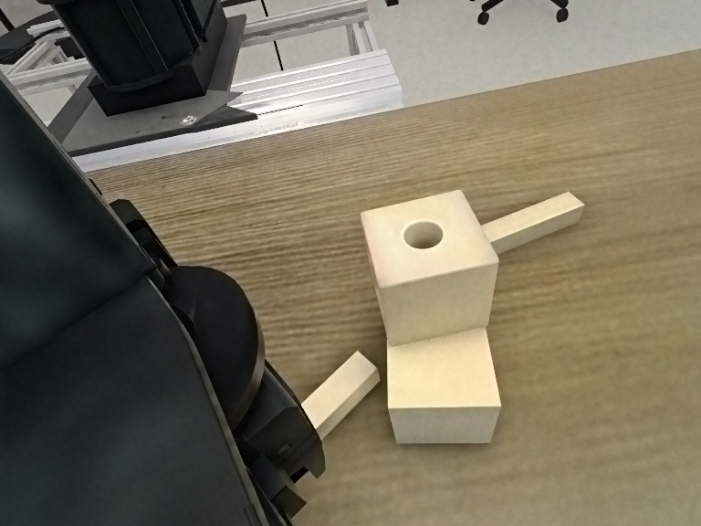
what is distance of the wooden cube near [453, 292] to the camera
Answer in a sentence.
It's roughly 0.102 m from the lens.
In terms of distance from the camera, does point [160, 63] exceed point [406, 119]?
Yes
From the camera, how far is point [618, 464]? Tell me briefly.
Around 0.116 m.
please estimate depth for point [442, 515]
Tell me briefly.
Around 0.115 m.
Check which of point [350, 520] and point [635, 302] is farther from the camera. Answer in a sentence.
Point [635, 302] sits farther back.
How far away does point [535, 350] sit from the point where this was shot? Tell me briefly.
Looks like 0.143 m.
